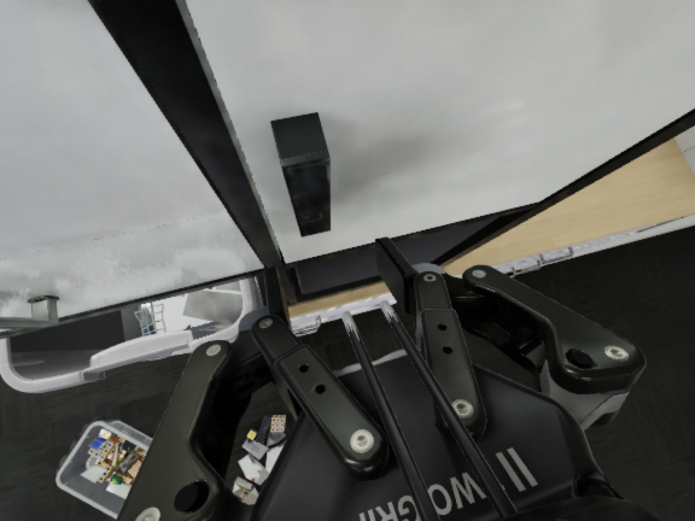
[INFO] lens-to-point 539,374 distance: 10.8 cm
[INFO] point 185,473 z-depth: 7.7 cm
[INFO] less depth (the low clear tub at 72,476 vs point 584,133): Point 584,133
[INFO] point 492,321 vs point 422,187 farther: Point 422,187
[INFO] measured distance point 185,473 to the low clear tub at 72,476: 179.0 cm
